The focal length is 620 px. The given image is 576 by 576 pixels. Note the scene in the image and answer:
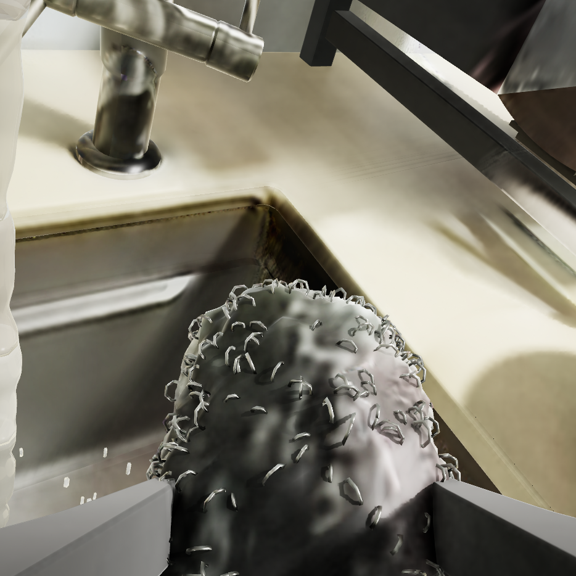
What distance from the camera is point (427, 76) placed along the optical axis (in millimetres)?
374

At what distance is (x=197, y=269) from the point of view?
342mm

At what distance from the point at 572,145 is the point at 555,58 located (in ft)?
0.604

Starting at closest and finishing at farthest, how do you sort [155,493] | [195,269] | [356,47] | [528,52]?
[155,493], [528,52], [195,269], [356,47]

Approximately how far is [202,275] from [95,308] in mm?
60

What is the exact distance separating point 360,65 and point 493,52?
0.677 feet

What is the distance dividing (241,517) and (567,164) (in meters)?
0.382

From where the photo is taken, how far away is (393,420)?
0.268 ft

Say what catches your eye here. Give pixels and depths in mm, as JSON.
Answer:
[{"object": "steel tap", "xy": [142, 42], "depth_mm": 255}, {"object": "metal tap fitting", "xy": [234, 55], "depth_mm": 252}, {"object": "black dish rack", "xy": [441, 108], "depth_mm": 358}, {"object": "steel wool scourer", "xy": [292, 378], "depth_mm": 84}]

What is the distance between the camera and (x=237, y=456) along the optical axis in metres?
0.079

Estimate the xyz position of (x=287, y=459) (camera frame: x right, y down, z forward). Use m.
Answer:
(0.000, 0.021, 0.078)

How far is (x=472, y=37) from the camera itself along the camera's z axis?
8.57 inches

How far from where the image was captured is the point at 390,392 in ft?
0.277

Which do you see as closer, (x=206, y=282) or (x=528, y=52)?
(x=528, y=52)

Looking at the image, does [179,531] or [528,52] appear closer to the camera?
[179,531]

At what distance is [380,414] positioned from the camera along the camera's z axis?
0.082 m

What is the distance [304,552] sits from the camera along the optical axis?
0.239 feet

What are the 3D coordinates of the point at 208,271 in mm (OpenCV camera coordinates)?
(-44, -9, 344)
